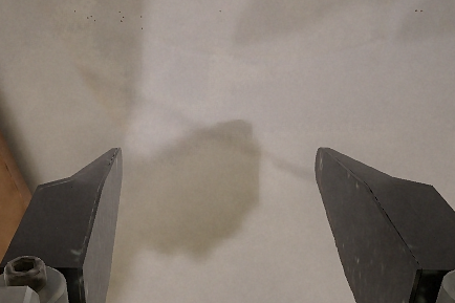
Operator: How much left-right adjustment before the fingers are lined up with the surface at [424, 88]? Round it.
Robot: right by 7 cm
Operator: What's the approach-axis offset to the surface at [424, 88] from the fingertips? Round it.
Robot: about 5 cm
